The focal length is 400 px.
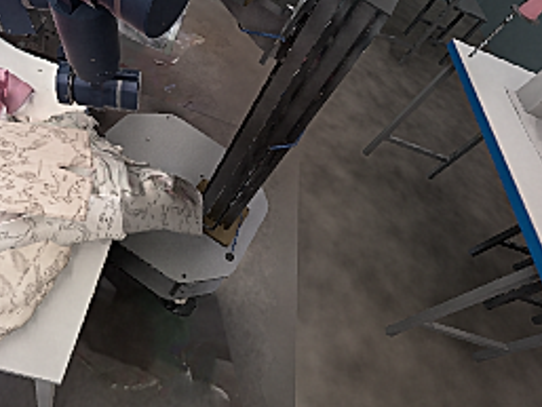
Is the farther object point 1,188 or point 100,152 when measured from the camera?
point 100,152

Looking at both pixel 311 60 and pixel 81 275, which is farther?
pixel 311 60

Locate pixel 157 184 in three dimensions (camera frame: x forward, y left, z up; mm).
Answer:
(826, 262, 47)

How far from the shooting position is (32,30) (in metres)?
0.790

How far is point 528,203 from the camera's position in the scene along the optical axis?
1.395m

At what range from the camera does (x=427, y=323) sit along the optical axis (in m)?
1.738

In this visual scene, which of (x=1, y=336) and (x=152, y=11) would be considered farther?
(x=1, y=336)

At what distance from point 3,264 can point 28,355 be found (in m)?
0.149

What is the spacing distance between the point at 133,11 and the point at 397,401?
174.3 cm

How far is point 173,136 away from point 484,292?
1157 millimetres

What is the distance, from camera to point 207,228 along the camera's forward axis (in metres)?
1.170

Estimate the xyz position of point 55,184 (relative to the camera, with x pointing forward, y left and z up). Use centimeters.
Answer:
(64.9, 39.3, 3.7)

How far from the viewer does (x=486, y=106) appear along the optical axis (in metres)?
1.665

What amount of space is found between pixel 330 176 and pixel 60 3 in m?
1.876

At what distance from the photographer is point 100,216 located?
0.705 meters

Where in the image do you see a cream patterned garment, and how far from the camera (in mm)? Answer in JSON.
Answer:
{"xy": [24, 180], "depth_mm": 618}

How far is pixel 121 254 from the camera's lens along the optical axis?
47.31 inches

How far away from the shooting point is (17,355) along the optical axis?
58.9cm
